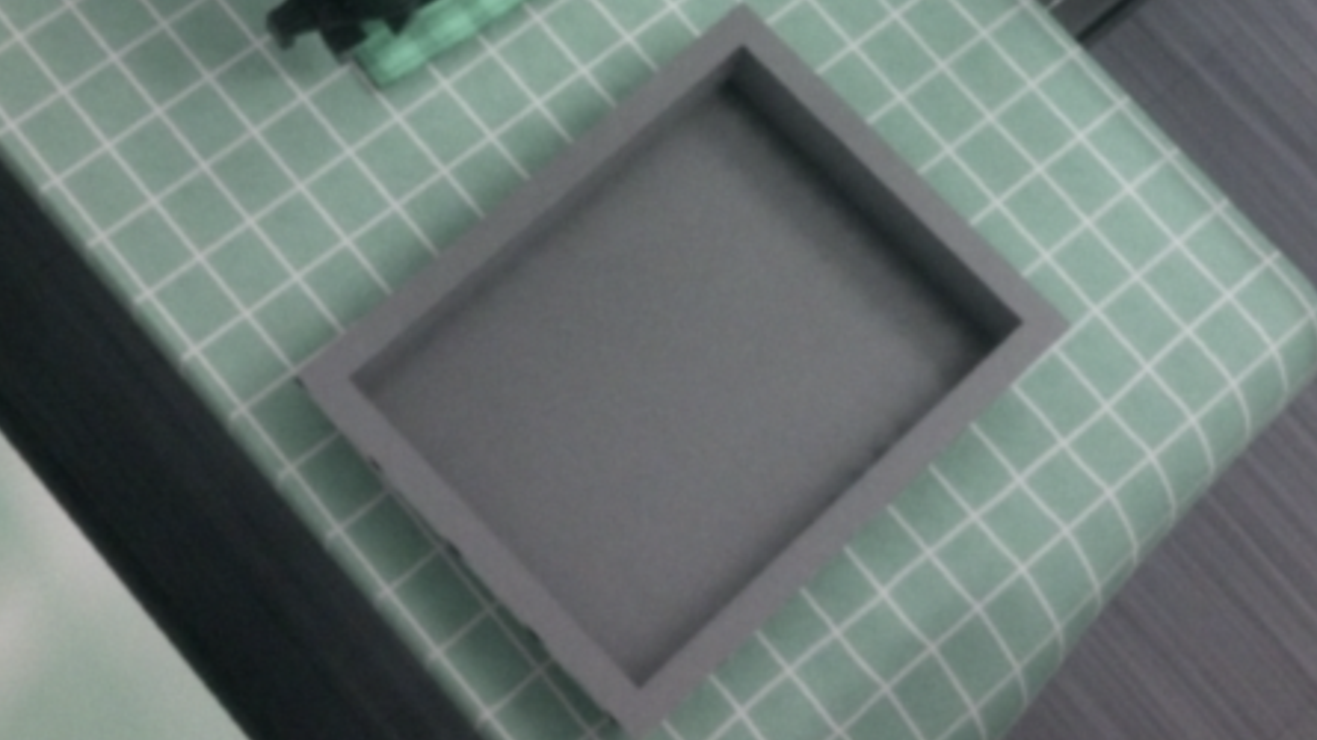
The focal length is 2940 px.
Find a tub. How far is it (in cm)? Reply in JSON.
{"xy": [800, 327], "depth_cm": 185.9}
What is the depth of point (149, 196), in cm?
183.7
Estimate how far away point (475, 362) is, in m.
1.816
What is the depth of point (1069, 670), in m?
2.563
